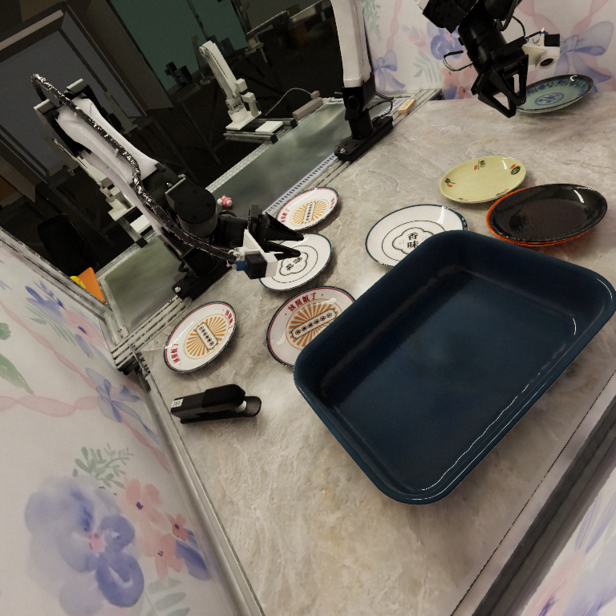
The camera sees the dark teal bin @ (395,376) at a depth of 45.3 cm.
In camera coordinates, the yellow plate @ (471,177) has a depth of 66.3 cm.
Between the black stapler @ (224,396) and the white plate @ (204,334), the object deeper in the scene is the white plate.
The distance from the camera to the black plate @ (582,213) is 49.0 cm.
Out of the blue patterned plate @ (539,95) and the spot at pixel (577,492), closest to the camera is the spot at pixel (577,492).
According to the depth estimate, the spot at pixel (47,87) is 50.0 cm from the camera.
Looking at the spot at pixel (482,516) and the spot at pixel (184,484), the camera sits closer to the spot at pixel (482,516).
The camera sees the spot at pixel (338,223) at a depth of 75.5 cm.
